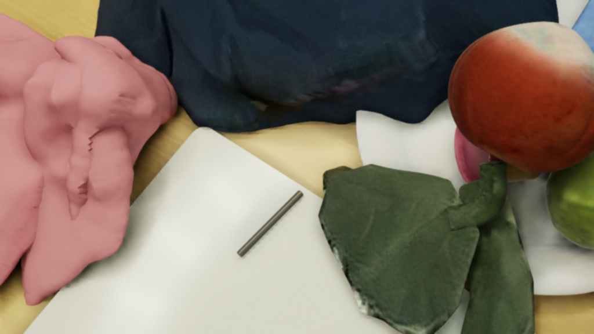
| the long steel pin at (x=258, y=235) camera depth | 417 millimetres |
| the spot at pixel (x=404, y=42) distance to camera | 409 millimetres |
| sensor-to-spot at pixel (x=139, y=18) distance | 458 millimetres |
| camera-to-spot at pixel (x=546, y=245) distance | 416 millimetres |
